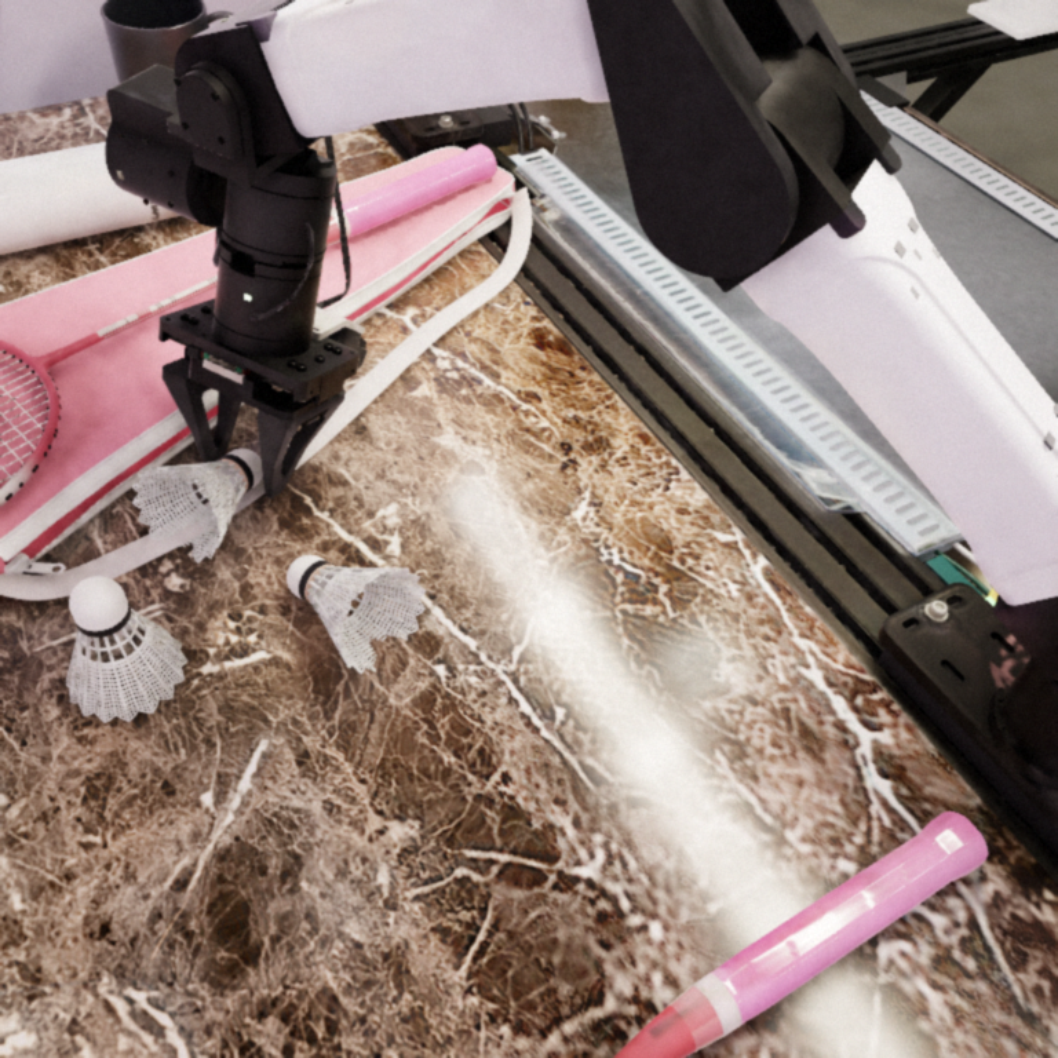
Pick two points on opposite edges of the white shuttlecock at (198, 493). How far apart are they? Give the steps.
Actual size ≈ 5.2 cm
Edge pixels: (157, 467), (232, 514)
Size in the image = √((232 − 157)² + (514 − 467)²) = 89 px
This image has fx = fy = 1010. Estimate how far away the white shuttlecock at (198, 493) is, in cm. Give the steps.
Depth = focal length × actual size / size in the image = 1010 × 5.2 / 89 = 59.0 cm
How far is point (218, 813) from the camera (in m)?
0.51
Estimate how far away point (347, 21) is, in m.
0.43
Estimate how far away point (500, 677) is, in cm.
57.3
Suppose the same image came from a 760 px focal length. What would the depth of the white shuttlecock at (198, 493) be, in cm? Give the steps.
Depth = focal length × actual size / size in the image = 760 × 5.2 / 89 = 44.4 cm
